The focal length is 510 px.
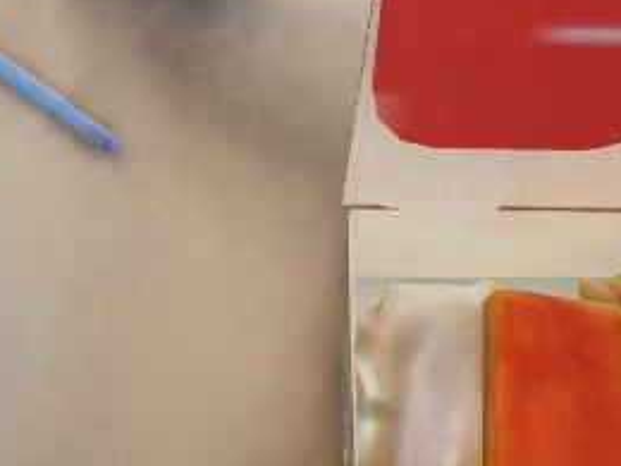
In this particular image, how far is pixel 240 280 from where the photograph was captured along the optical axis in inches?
7.63

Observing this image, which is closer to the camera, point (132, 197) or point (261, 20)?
point (132, 197)

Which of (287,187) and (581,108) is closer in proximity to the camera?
(581,108)

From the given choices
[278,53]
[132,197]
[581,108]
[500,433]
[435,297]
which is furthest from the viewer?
[278,53]

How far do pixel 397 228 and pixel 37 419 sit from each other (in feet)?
0.440

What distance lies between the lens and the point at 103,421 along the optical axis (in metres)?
0.171

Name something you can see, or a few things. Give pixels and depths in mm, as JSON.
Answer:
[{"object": "blue pen", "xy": [20, 82], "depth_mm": 228}]

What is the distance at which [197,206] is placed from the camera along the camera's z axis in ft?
0.684

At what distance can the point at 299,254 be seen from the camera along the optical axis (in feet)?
0.652

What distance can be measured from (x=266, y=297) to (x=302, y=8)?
0.507 feet

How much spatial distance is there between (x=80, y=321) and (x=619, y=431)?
0.566 ft

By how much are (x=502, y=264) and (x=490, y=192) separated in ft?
0.234

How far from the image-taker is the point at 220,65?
0.243 m

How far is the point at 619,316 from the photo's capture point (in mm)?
141

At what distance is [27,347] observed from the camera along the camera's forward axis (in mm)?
182

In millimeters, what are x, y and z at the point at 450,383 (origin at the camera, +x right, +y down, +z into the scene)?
(39, 41, 140)

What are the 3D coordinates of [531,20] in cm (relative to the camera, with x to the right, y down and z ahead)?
(3.0, -2.9, 7.0)

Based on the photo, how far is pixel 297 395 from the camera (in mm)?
175
